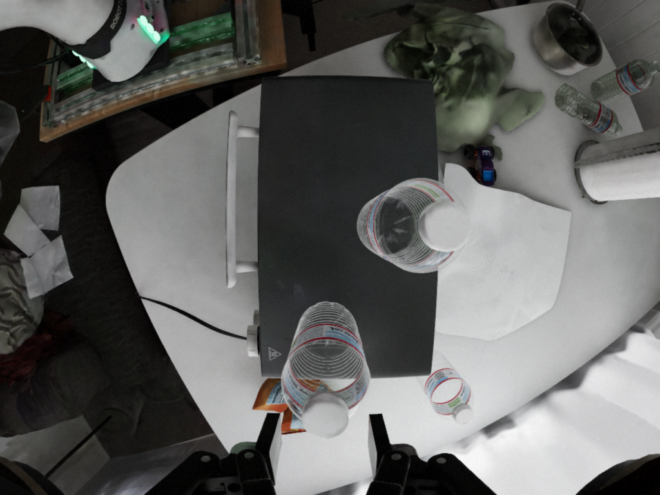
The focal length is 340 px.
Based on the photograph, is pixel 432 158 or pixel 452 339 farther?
pixel 452 339

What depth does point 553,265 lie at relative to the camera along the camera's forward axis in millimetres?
563

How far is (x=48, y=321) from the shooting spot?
86.1 centimetres

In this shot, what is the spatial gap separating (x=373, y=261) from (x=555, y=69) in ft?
1.962

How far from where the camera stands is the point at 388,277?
0.365m

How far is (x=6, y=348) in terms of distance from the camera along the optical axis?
0.754 meters

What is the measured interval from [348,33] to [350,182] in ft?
4.082

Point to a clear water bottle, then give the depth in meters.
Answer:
(338, 349), 0.215 meters

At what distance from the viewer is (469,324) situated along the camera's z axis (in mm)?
575

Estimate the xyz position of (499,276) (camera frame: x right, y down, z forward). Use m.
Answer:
(0.308, 0.052, 0.564)

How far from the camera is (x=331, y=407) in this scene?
0.565ft

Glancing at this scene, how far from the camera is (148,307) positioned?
0.577 m

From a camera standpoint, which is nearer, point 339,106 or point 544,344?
point 339,106

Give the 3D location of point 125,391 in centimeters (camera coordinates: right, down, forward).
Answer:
(-101.3, 71.3, 136.1)

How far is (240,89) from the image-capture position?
1278 mm

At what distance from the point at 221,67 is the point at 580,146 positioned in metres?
0.720

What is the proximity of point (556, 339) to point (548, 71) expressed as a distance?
565 millimetres
